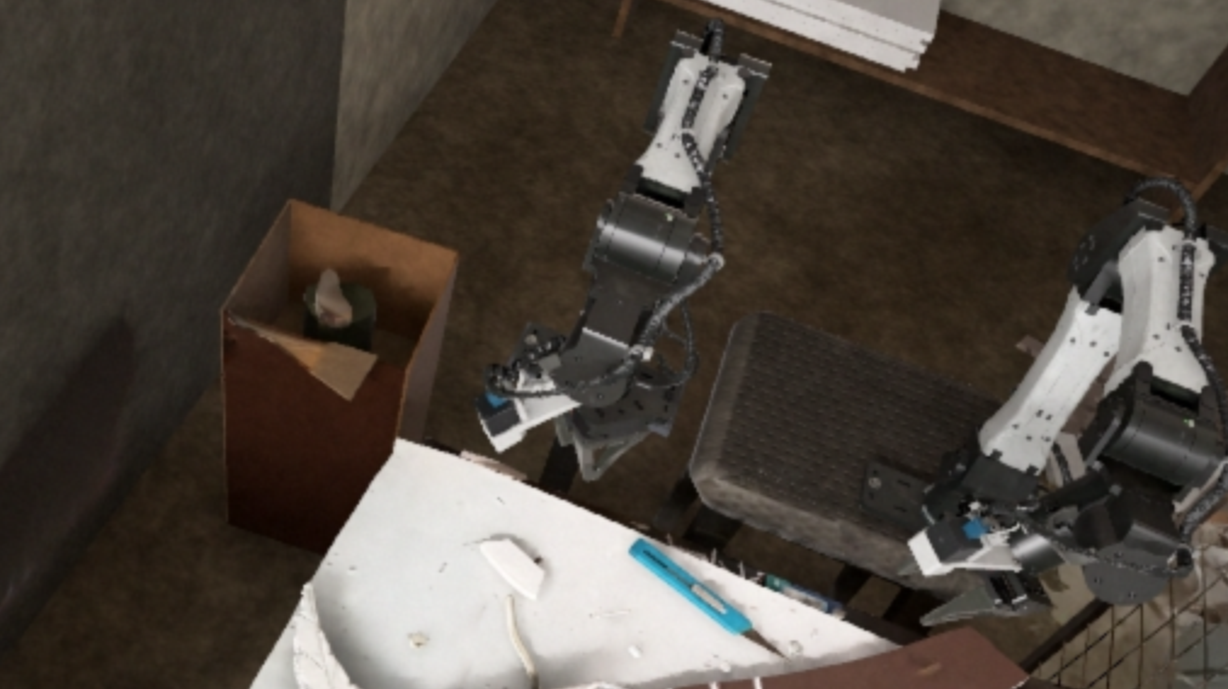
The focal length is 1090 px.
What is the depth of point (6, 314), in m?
1.187
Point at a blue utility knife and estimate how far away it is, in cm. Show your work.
Position in the image: (671, 576)
Edges: (633, 545), (780, 657)
Size in pixels = sqrt((780 - 633)**2 + (657 - 545)**2) = 185 px
Real size ~ 18.5 cm
Distance from the camera = focal length * real size / size in pixels = 1090 * 18.5 / 185 = 109.0 cm
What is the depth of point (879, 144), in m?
2.706
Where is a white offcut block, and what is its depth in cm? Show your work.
Position in the image: (525, 568)
Edges: (490, 541), (538, 589)
Size in pixels = sqrt((538 - 490)**2 + (589 - 541)**2) = 68 px
Real size ~ 7.0 cm
Distance from the camera = focal length * real size / size in pixels = 1090 * 7.0 / 68 = 112.2 cm
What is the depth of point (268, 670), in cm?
101.6
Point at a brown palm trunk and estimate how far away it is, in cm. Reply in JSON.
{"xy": [954, 668], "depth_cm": 113.2}
